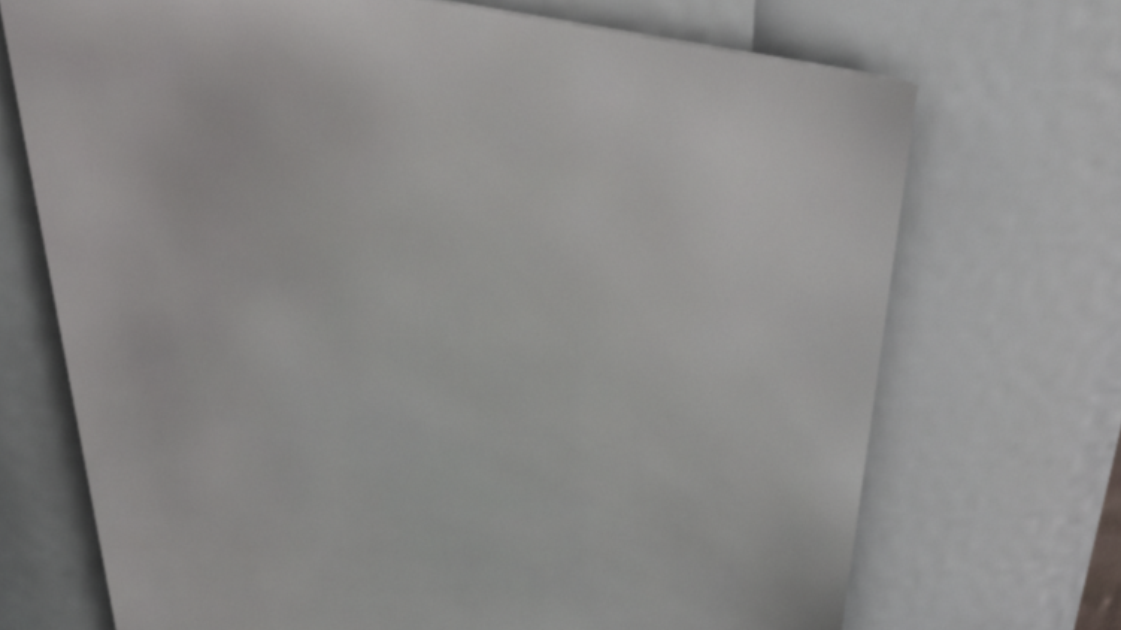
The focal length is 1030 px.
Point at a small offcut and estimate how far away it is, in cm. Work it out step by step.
Location: (527, 397)
Edge pixels: (76, 412), (856, 522)
Span in the image = √((856 - 76)² + (522 - 412)²) = 788 px
Real span ≈ 7.5 cm
Distance from the camera = focal length × real span / span in the image = 1030 × 7.5 / 788 = 9.8 cm
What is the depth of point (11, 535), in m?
0.104
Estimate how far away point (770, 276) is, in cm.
9.0
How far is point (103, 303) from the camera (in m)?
0.090
